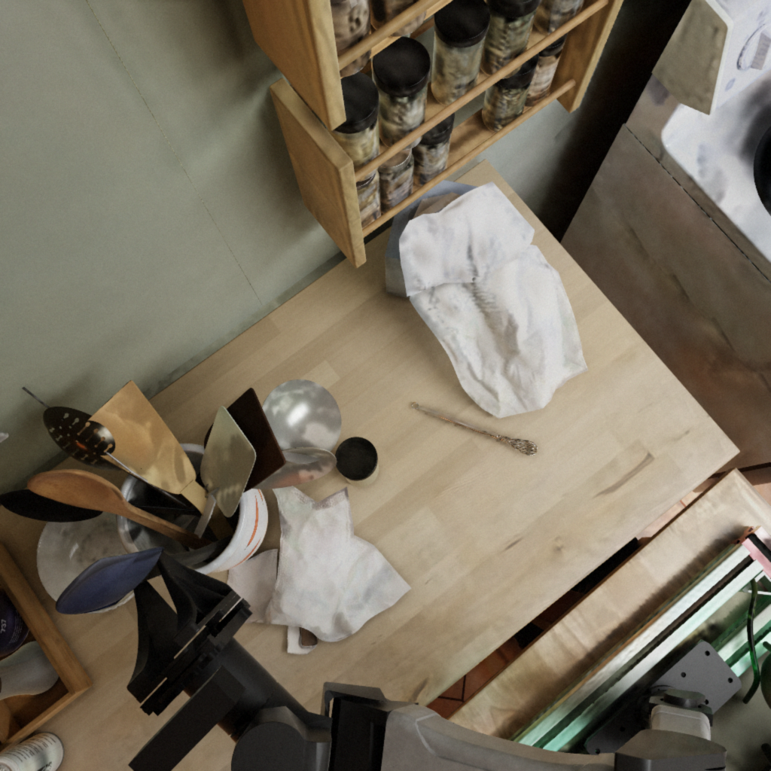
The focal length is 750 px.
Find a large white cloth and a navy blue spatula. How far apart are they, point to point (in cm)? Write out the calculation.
Large white cloth: at (468, 242), depth ≈ 87.1 cm
Navy blue spatula: at (92, 596), depth ≈ 60.1 cm
Gap across the image ≈ 47.3 cm
Depth gap = 87.1 - 60.1 = 27.0 cm
Distance = √(gap across the image² + depth gap²) = √(47.3² + 27.0²) = 54.5 cm
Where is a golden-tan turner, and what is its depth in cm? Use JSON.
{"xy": [140, 424], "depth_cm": 77.9}
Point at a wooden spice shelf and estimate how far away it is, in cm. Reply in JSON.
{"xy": [339, 208], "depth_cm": 69.6}
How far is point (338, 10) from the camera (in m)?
0.474
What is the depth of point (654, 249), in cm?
125.4
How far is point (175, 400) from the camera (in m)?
1.000
